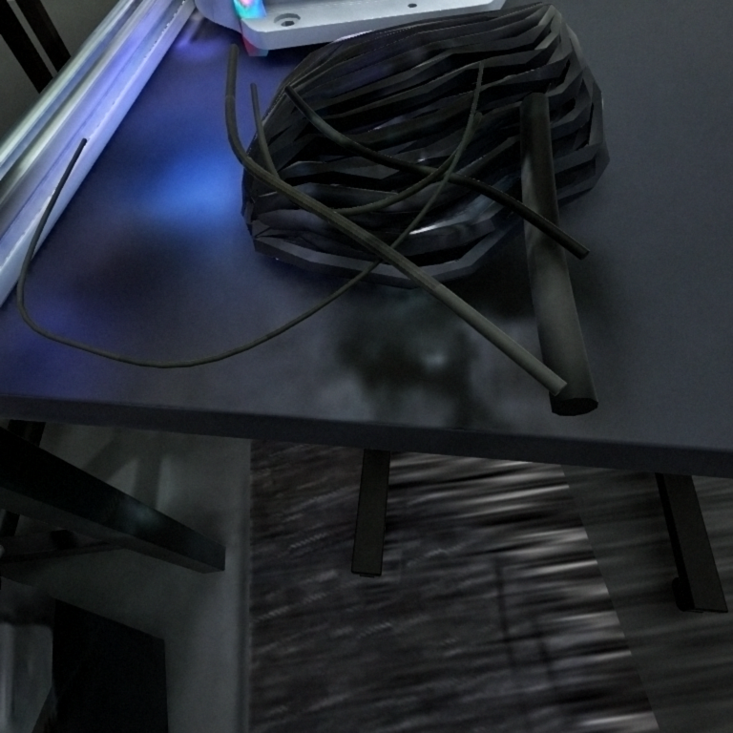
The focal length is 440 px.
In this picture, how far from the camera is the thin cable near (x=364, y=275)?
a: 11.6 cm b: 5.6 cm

a

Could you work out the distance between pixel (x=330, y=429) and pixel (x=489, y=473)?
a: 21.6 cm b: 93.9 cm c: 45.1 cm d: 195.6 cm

b

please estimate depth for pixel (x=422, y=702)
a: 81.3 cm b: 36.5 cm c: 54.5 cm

a

